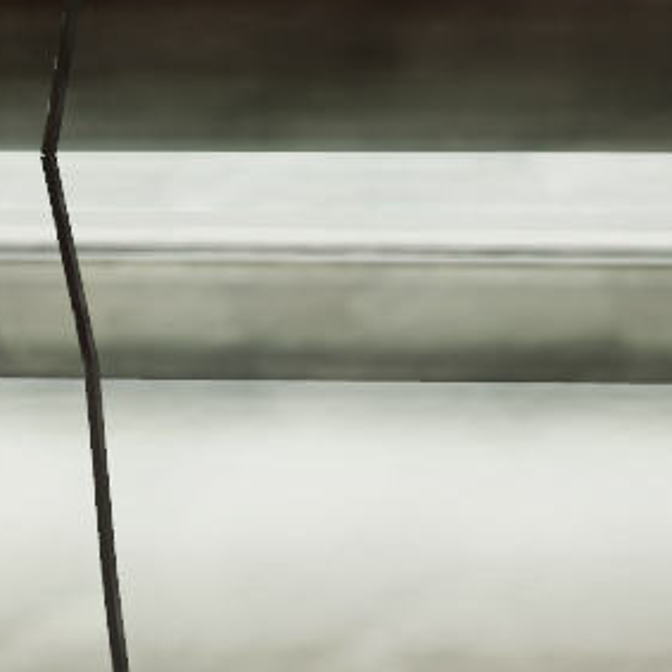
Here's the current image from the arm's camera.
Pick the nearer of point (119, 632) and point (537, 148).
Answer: Point (119, 632).
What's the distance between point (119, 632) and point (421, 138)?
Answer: About 2.8 in.
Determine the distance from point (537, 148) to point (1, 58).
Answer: About 2.3 in.
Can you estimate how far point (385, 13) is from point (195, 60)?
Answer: About 0.8 in.
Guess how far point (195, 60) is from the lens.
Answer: About 6.3 in.
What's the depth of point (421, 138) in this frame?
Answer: About 6.5 in.
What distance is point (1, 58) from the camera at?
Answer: About 6.3 in.
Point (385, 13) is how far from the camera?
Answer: About 6.2 in.
